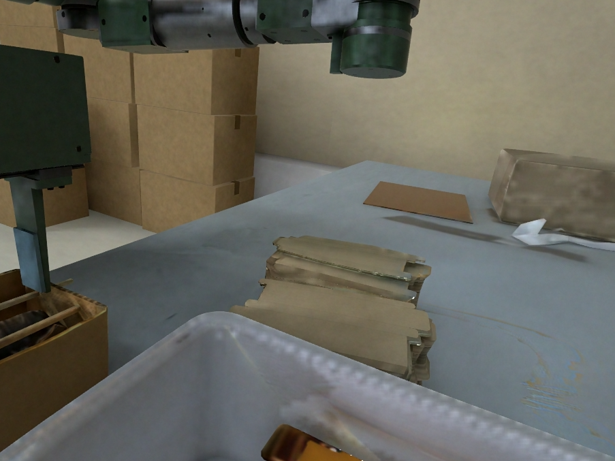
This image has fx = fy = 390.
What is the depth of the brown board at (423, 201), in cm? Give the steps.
True size ≈ 23.9 cm
Opposite edges: (371, 192), (469, 209)
Size in the image = √((469 − 371)² + (209 − 192)²) = 99 px
Distance from the camera = focal length × true size / size in the image = 390 × 23.9 / 99 = 94.2 cm
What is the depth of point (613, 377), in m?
0.380
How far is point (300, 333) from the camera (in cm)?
26.2
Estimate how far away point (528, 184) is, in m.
0.835
